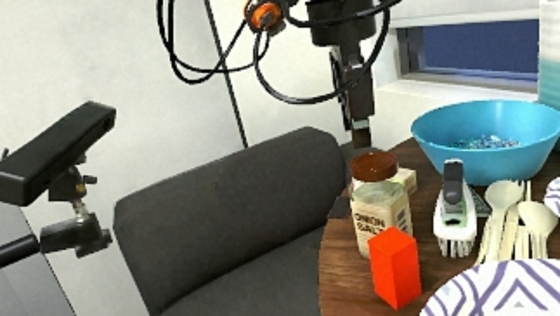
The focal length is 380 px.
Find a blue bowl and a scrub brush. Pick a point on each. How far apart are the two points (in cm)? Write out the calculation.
Blue bowl: pixel (520, 115), depth ≈ 52.8 cm
Scrub brush: pixel (449, 226), depth ≈ 37.4 cm
Offset across the image ≈ 20.4 cm
Depth offset = 52.8 - 37.4 = 15.4 cm
Total distance = √(offset across the image² + depth offset²) = √(20.4² + 15.4²) = 25.6 cm
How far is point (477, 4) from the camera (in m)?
1.242
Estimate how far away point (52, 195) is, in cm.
39.0
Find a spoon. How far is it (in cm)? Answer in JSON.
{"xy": [503, 190], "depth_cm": 44.3}
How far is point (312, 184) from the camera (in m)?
1.569
